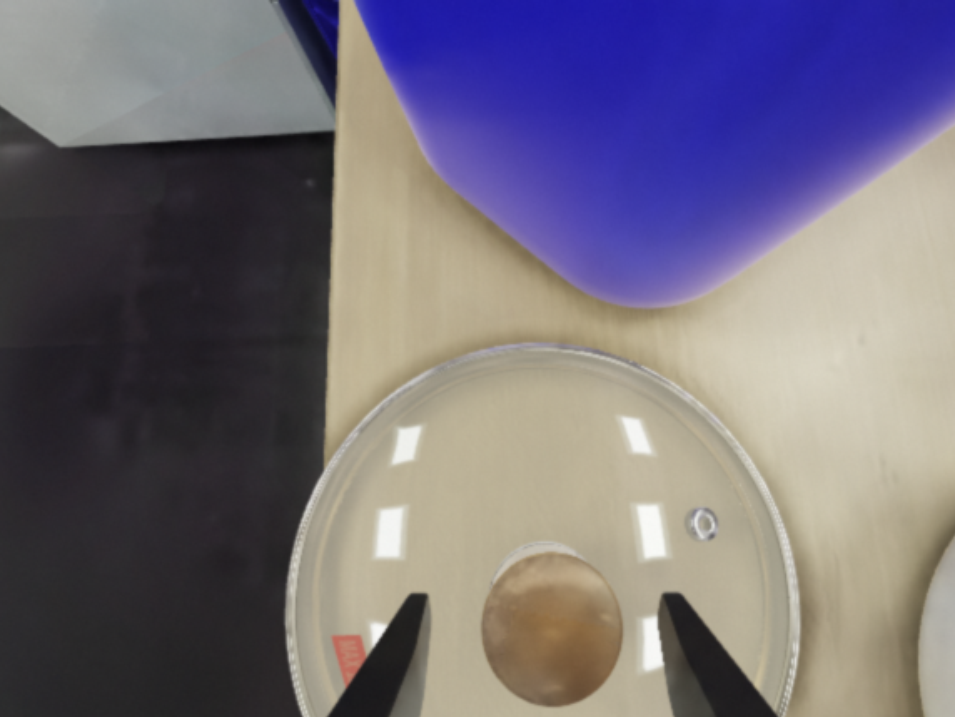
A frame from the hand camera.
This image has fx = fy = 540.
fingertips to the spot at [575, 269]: 108 mm
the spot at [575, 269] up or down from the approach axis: up
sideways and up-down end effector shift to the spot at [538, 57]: left 2 mm; up 108 mm
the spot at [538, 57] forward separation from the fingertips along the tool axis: 37 mm
